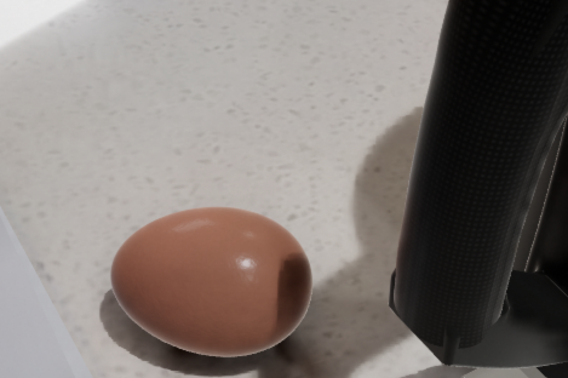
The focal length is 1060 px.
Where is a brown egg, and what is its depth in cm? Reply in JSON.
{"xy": [207, 269], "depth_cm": 29.6}
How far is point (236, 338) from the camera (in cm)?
30.3
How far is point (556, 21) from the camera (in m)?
0.178
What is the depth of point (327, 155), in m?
0.389
